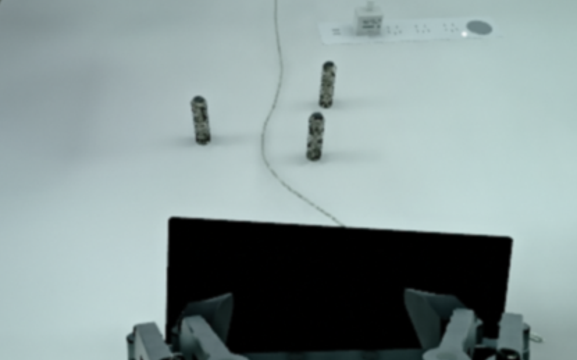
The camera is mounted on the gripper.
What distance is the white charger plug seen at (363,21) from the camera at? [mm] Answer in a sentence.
The camera is separated from the white charger plug seen at (363,21) by 694 millimeters.
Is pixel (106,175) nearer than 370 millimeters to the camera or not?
No
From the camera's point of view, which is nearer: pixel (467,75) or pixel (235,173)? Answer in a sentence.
Looking at pixel (467,75) and pixel (235,173), what sits nearer the lens is pixel (235,173).
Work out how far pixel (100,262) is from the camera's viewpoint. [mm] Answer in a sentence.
The depth of pixel (100,262) is 453 millimeters.
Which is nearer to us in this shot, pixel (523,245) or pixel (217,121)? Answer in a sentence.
Comparing pixel (523,245) with pixel (217,121), the nearer to the camera is pixel (523,245).
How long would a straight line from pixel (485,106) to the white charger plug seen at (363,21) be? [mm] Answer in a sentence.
Taking depth into account, pixel (485,106) and the white charger plug seen at (363,21) are 203 millimeters apart.
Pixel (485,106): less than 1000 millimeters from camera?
Yes
